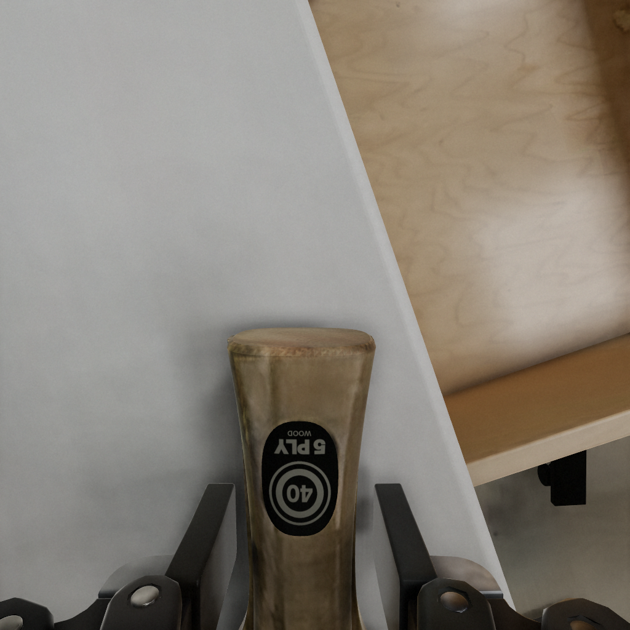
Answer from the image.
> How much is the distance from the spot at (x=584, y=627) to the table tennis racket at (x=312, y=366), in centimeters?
My estimate is 5.9 centimeters.
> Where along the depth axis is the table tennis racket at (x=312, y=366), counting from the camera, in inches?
I'd say 3.4 inches.
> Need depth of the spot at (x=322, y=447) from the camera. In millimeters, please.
That's 90 millimeters.
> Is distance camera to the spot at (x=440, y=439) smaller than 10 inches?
Yes.
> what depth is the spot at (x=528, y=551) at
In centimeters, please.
Its depth is about 104.8 centimeters.
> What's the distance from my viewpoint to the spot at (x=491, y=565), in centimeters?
13.0 centimeters.
